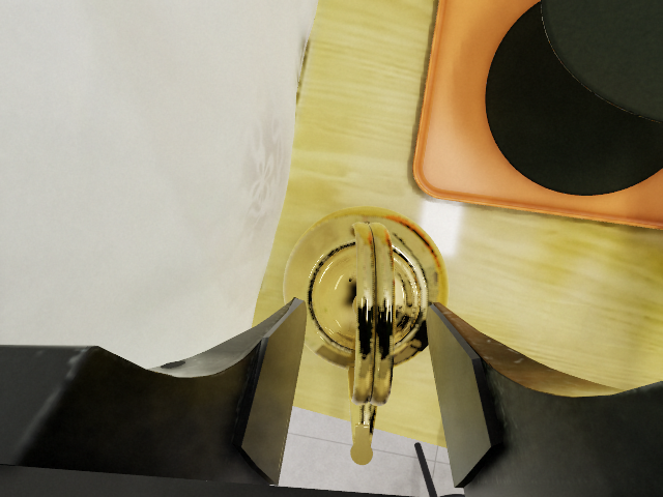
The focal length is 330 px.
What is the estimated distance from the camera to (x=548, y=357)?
0.308m

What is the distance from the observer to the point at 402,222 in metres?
0.242

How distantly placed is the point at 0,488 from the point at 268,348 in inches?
2.67

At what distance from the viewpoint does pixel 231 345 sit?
0.094 metres

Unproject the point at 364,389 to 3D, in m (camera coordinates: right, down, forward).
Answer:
(0.015, 0.066, 0.156)

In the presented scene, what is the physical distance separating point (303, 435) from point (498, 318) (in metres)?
1.005

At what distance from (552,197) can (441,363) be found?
25.3cm

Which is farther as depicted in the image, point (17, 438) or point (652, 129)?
point (652, 129)

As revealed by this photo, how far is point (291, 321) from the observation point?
122mm

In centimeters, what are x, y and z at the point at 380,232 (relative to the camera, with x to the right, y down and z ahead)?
(2.6, -0.8, 17.6)

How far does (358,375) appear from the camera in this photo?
15.3cm

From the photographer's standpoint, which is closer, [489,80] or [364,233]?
[364,233]

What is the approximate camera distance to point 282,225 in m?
0.325

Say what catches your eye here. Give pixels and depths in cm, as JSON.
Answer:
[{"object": "gold teapot", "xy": [356, 230], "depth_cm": 18.1}, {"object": "orange tray", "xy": [463, 156], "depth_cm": 30.3}]

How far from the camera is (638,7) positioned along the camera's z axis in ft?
0.566

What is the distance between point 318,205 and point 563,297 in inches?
9.43

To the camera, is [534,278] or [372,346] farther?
[534,278]

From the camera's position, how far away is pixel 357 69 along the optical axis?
310 millimetres
